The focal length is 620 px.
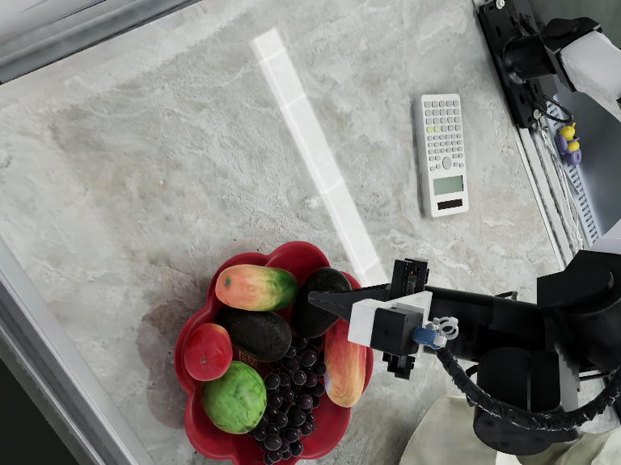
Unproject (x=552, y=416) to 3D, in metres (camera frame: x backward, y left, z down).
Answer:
(-0.427, -0.166, 0.126)

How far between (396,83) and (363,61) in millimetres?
61

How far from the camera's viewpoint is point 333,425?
71.0 cm

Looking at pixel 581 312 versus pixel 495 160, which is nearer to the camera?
pixel 581 312

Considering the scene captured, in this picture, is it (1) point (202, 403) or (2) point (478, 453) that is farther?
(2) point (478, 453)

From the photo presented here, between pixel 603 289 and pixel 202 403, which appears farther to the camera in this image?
pixel 202 403

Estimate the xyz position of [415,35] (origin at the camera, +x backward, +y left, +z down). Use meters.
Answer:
(-0.838, -0.141, -0.266)

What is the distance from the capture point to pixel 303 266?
0.69m

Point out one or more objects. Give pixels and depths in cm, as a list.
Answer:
- white calculator [436, 197]: 84.4 cm
- green round fruit [241, 397]: 60.2 cm

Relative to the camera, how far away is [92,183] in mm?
585

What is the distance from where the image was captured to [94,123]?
0.59m

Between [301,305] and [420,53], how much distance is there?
404 millimetres

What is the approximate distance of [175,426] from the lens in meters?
0.64

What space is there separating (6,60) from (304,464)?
0.55m

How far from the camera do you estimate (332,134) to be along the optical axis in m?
0.76

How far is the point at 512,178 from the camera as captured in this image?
0.97 metres

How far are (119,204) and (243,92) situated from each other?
190 mm

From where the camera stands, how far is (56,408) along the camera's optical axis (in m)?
0.64
